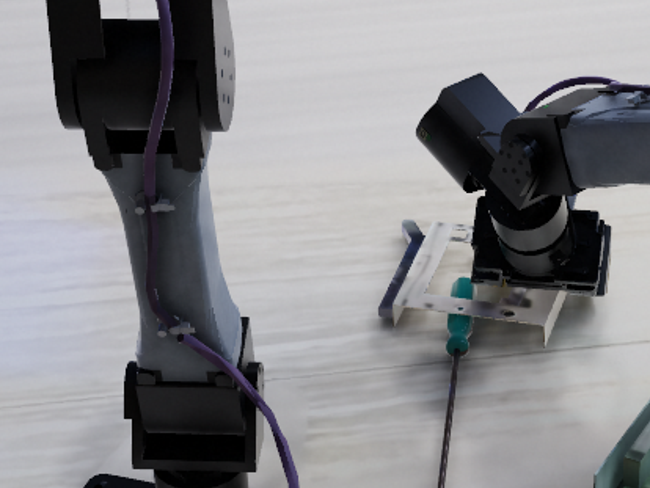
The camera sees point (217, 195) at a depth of 5.5 feet.
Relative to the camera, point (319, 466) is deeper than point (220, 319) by 0.6 feet.
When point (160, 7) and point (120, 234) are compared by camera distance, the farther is point (120, 234).
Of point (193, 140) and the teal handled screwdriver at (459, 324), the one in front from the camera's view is point (193, 140).
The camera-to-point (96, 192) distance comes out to 5.5 feet.
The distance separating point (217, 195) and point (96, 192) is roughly 0.4 feet.
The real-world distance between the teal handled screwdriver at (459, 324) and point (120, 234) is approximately 1.1 feet.
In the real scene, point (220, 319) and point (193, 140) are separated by 0.5 feet, point to point.
